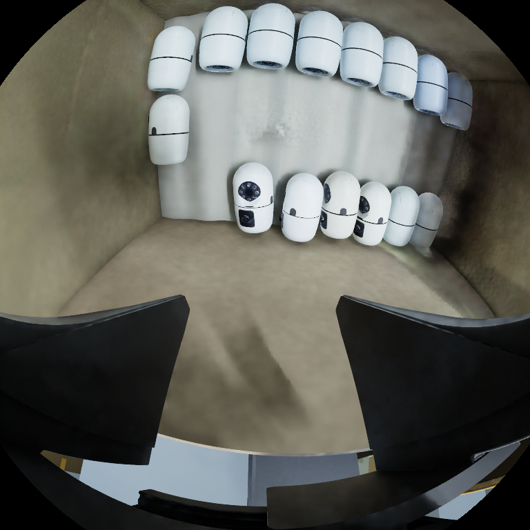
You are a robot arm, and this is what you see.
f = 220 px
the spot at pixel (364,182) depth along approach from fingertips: 33 centimetres.
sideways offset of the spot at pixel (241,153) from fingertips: Left: 4 centimetres.
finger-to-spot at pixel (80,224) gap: 25 centimetres.
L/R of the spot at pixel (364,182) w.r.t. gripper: Right.
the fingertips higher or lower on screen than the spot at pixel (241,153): Lower.
